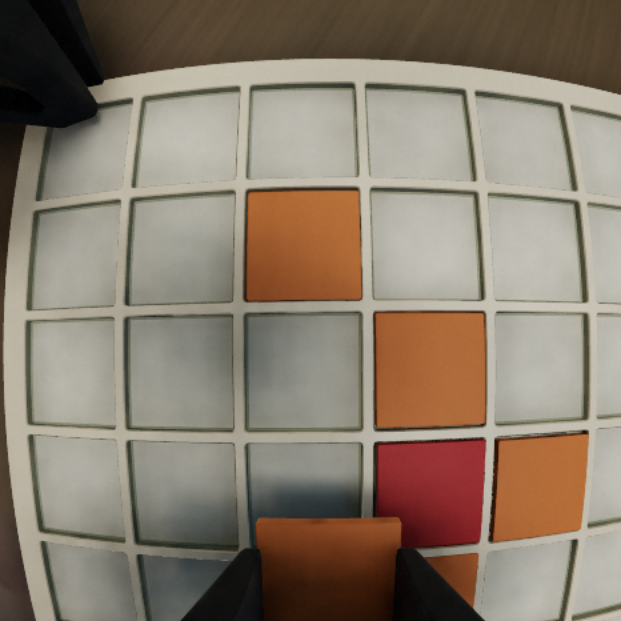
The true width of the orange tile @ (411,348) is 2.6 cm.
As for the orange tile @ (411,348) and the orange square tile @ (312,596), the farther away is the orange tile.
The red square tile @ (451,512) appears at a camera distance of 10.3 cm.
